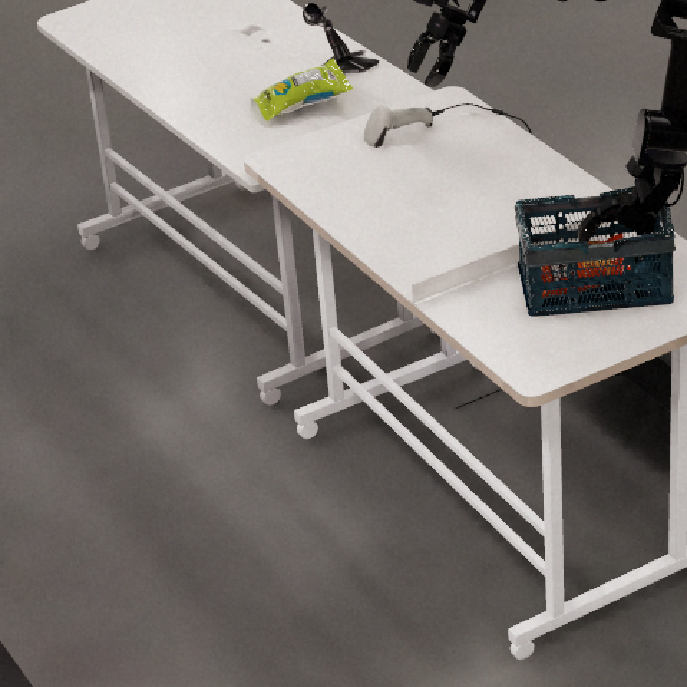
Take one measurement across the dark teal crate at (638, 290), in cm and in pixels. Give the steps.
True size ≈ 31.1 cm
Opposite edges: (519, 257), (673, 243)
Size in the image = √((673 − 519)² + (257 − 243)²) = 155 px
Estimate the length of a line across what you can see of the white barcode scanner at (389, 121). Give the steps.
True size ≈ 16.3 cm
Opposite edges: (364, 132), (427, 107)
Size in the image = √((427 − 364)² + (132 − 107)²) = 68 px
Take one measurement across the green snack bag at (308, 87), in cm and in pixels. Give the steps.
True size ≈ 22.7 cm
Opposite edges: (258, 107), (344, 74)
Size in the image = √((344 − 258)² + (107 − 74)²) = 92 px
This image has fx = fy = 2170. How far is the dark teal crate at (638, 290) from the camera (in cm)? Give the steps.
Depth = focal length × true size ÷ size in the image = 2170 × 31.1 ÷ 155 = 435.4 cm
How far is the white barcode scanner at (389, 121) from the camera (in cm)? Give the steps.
Depth = focal length × true size ÷ size in the image = 2170 × 16.3 ÷ 68 = 520.2 cm
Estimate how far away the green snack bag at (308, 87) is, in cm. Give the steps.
Depth = focal length × true size ÷ size in the image = 2170 × 22.7 ÷ 92 = 535.4 cm
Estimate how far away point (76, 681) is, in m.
4.697
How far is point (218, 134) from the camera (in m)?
5.238
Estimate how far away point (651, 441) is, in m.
5.309
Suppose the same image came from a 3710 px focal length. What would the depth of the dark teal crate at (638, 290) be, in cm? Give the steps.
Depth = focal length × true size ÷ size in the image = 3710 × 31.1 ÷ 155 = 744.4 cm
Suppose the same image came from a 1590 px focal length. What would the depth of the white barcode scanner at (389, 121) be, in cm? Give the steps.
Depth = focal length × true size ÷ size in the image = 1590 × 16.3 ÷ 68 = 381.1 cm
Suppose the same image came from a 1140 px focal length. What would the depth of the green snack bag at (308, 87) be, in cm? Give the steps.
Depth = focal length × true size ÷ size in the image = 1140 × 22.7 ÷ 92 = 281.3 cm
